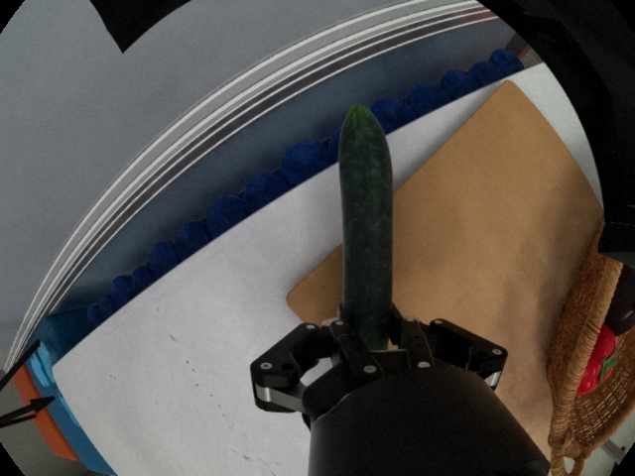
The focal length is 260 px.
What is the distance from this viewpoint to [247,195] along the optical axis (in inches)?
15.81

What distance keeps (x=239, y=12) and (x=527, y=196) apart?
1.224 ft

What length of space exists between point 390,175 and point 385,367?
0.422 feet

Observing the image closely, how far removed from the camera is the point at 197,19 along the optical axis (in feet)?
0.62

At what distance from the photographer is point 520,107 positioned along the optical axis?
0.20 m

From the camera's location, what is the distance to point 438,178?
0.22m

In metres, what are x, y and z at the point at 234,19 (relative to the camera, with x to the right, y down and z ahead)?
(-0.096, -0.252, 0.214)

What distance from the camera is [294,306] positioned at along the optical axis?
236 mm

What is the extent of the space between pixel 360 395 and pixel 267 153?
1.995 feet

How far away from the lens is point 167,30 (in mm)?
179

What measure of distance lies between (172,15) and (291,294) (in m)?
0.31

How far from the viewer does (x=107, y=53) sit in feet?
0.51

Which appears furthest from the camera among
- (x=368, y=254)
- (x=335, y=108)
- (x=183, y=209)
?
(x=183, y=209)

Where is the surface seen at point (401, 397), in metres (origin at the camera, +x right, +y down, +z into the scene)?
(0.023, 0.044, 0.060)

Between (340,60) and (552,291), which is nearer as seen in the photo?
(552,291)

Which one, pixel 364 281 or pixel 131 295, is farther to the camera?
pixel 131 295

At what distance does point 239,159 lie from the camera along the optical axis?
555 mm
